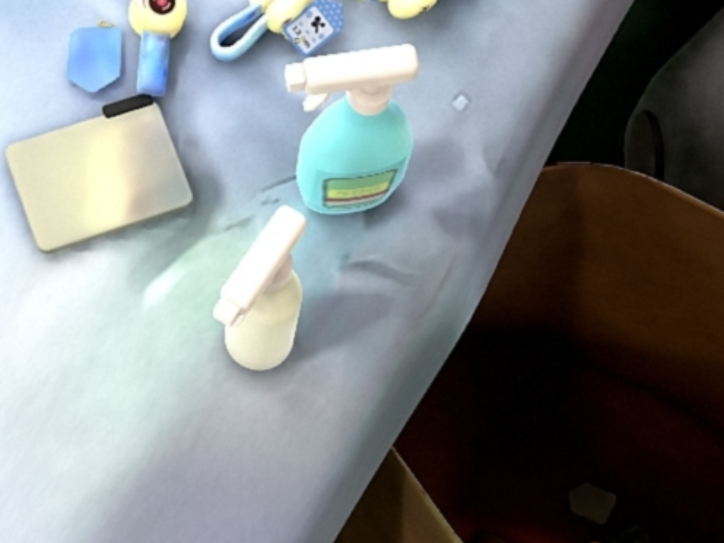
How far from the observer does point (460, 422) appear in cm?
221.1

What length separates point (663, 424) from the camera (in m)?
2.231

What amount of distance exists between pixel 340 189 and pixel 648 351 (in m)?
0.739

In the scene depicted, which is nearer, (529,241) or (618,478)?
(529,241)

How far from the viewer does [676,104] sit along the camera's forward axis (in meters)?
2.107

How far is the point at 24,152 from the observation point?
152.9 cm

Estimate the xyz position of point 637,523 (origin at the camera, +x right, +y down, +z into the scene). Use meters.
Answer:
(0.302, 0.277, 2.193)

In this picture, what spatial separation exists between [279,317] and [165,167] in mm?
210

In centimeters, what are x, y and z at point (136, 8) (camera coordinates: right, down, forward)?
(-17.5, -20.5, 154.5)

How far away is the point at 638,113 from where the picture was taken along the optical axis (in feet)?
7.197

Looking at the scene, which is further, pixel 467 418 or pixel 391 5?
pixel 467 418

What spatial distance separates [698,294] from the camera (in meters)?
1.928

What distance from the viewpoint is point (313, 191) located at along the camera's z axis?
4.890ft

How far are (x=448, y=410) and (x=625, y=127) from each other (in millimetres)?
385

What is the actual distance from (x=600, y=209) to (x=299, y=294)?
1.727 ft

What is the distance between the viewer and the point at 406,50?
1.326 meters

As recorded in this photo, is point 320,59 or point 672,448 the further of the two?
point 672,448
